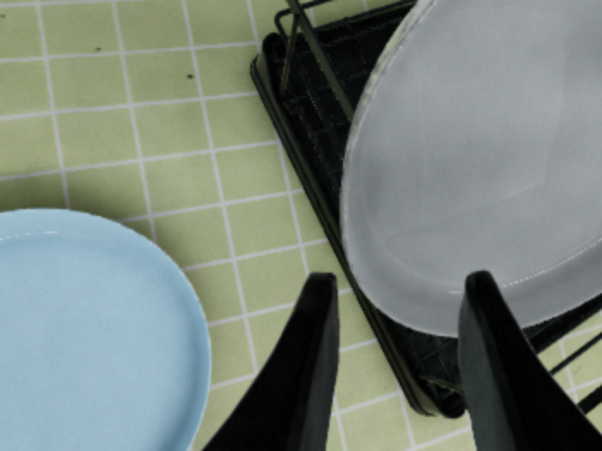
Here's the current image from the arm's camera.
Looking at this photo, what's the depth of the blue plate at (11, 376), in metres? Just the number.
0.331
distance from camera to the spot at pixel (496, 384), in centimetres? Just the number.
9.5
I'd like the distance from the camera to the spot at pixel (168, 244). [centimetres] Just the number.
37.8
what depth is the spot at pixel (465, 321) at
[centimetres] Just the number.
11.9
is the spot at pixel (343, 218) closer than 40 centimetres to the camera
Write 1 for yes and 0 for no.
1
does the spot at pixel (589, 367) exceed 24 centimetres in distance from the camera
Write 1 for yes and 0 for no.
1
